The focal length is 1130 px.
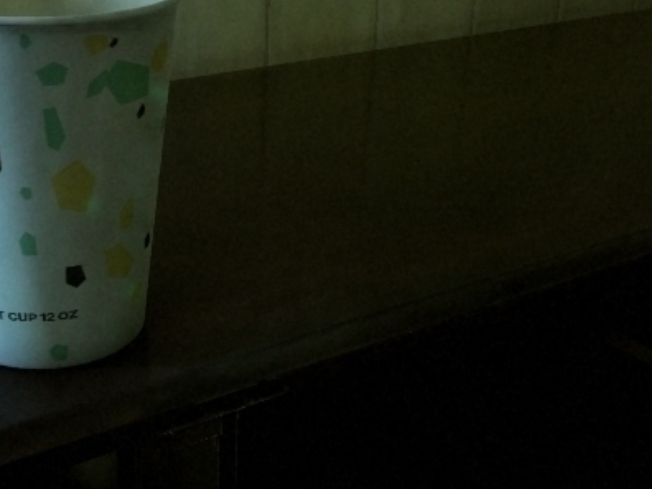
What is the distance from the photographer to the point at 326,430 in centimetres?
64.9

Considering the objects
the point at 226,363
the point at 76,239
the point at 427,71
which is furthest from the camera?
the point at 427,71

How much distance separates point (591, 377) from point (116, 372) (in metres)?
0.196

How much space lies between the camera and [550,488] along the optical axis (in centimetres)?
47.7

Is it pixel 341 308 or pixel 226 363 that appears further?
pixel 341 308

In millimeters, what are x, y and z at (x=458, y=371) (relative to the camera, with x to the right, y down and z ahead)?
(63, 60, 539)

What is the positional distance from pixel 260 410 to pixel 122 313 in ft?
1.213

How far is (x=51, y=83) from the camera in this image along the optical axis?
0.979ft

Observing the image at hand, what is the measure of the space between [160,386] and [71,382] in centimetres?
2.7

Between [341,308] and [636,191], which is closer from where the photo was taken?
[341,308]

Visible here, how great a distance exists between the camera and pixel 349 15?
0.703 m

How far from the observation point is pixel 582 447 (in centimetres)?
45.7

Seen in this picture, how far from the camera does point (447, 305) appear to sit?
0.403 m

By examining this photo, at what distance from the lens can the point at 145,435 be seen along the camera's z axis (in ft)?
1.136

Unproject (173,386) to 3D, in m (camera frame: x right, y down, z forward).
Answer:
(-0.046, 0.043, 0.343)

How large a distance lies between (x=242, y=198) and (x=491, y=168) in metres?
0.121

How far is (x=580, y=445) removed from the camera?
45.7cm
